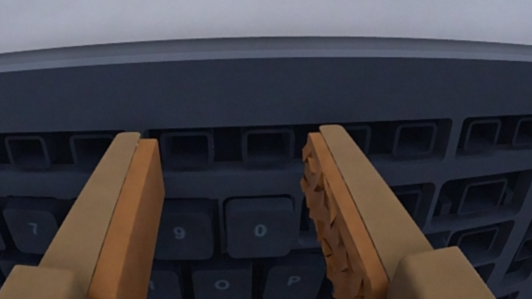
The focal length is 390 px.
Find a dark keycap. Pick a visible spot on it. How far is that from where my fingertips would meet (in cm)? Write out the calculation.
Where the fingertips would meet: at (231, 164), depth: about 6.9 cm
Dark keycap: at (246, 237), depth: about 8.9 cm
Ahead = object depth - fingertip depth = 8.9 - 6.9 = 2.0 cm
Right of the fingertips: about 0.4 cm
Down from the fingertips: about 2.0 cm
Straight-line distance = sqrt(ahead^2 + right^2 + down^2) = sqrt(2.0^2 + 0.4^2 + 2.0^2) = 2.9 cm
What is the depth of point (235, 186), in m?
0.087
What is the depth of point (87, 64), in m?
0.076
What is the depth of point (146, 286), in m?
0.049
